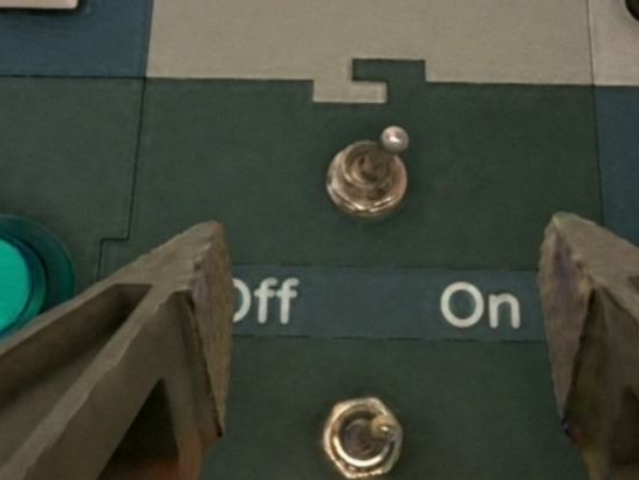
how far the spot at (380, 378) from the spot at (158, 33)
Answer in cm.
9.2
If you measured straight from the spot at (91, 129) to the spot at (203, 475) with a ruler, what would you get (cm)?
7.8
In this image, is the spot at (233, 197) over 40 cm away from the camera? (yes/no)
no
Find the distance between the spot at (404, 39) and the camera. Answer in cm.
19.5
